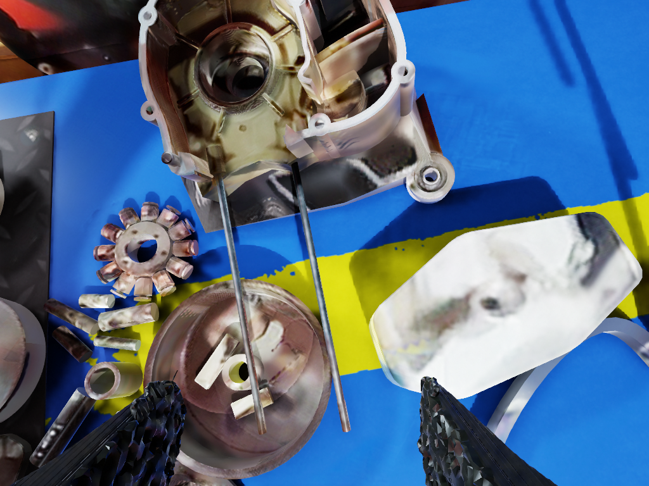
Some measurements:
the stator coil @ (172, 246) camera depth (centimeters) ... 34.9
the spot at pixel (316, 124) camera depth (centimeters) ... 26.1
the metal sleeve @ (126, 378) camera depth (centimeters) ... 30.6
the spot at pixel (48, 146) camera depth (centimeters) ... 40.0
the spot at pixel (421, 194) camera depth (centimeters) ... 34.2
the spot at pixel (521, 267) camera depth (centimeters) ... 29.6
